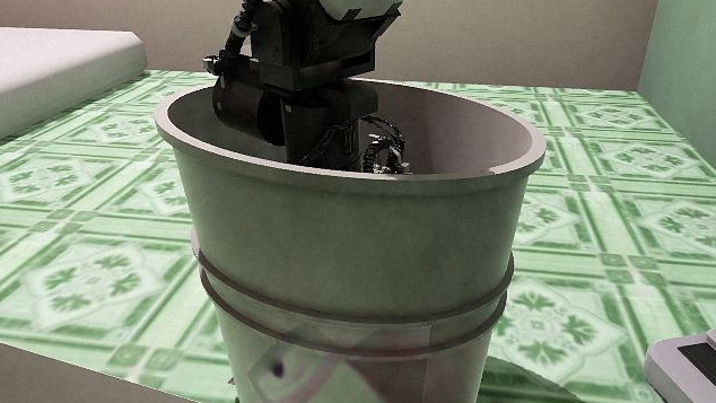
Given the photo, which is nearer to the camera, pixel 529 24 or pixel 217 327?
pixel 217 327

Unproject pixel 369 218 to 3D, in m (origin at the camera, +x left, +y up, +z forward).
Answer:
(-0.007, -0.011, 0.333)

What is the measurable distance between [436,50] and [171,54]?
894 millimetres

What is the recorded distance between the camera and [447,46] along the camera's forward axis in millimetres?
1685

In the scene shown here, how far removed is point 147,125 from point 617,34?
1.344 meters

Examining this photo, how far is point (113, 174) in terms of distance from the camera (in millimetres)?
1102

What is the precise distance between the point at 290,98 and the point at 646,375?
0.492m

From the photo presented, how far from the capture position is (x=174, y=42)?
72.36 inches

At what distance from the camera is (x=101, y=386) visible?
0.191 meters

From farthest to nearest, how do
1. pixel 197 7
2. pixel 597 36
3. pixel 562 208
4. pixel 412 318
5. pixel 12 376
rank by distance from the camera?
pixel 197 7 > pixel 597 36 > pixel 562 208 > pixel 412 318 > pixel 12 376

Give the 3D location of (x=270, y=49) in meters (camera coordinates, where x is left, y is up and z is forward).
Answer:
(0.055, 0.096, 0.343)

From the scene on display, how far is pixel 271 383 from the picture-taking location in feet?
1.452

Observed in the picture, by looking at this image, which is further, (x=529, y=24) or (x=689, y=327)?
(x=529, y=24)

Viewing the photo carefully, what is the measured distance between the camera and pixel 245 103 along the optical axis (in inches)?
16.39

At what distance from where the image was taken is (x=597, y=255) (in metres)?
0.816

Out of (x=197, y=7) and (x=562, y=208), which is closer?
(x=562, y=208)

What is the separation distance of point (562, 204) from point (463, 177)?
715mm

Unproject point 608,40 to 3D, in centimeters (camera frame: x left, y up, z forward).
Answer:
(-74.4, 48.0, 159.4)

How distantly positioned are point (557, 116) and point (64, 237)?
1.172 m

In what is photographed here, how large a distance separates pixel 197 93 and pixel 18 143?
0.990 m

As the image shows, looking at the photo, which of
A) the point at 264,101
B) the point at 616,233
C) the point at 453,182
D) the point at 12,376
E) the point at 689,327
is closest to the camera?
the point at 12,376

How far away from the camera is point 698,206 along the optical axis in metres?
0.960

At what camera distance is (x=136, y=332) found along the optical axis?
671mm
